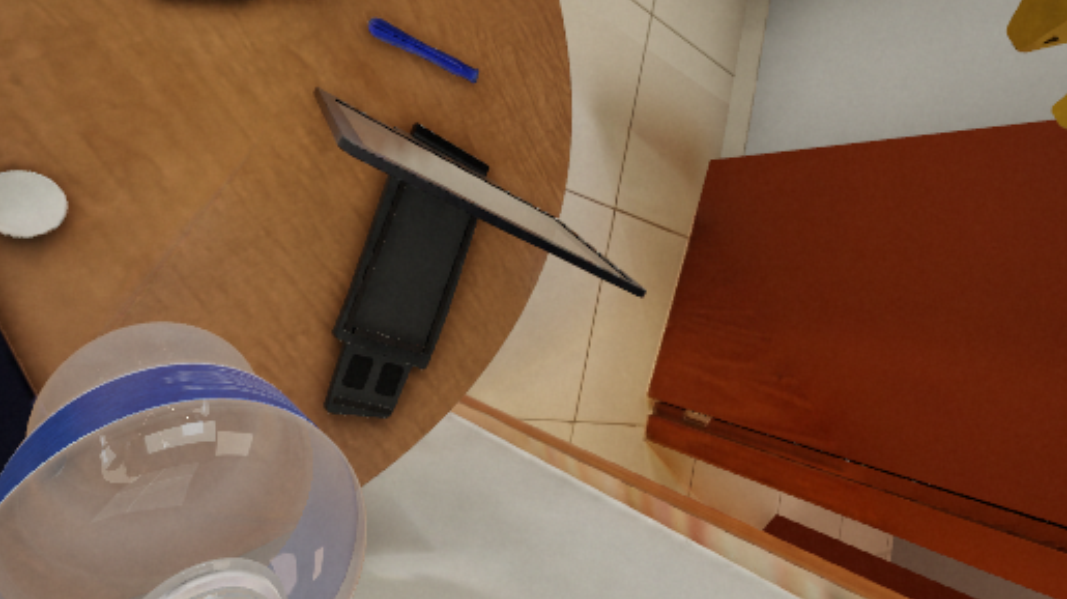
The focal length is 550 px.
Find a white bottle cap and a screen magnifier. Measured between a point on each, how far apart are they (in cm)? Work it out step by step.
White bottle cap: pixel (23, 191), depth ≈ 25.2 cm
Screen magnifier: pixel (411, 295), depth ≈ 37.3 cm
Offset across the image ≈ 15.5 cm
Depth offset = 37.3 - 25.2 = 12.1 cm
Total distance = √(offset across the image² + depth offset²) = √(15.5² + 12.1²) = 19.7 cm
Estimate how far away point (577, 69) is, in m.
1.475
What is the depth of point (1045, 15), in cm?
24.1
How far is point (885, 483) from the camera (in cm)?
120.5
